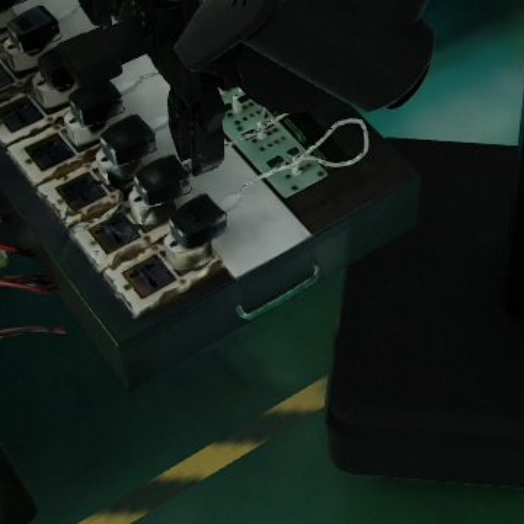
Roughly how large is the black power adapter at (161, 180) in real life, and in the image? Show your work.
Actual size ≈ 5.5 cm
Opposite edges: (136, 191), (186, 170)
Apparent size = √((186 - 136)² + (191 - 170)²) = 54 px
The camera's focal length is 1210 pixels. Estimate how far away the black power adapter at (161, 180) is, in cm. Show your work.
Depth = focal length × actual size / apparent size = 1210 × 5.5 / 54 = 123.2 cm
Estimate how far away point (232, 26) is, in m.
0.764
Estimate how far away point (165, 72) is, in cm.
116.9
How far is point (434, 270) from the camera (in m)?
1.882
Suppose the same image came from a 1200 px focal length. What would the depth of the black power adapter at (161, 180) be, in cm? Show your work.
Depth = focal length × actual size / apparent size = 1200 × 5.5 / 54 = 122.2 cm
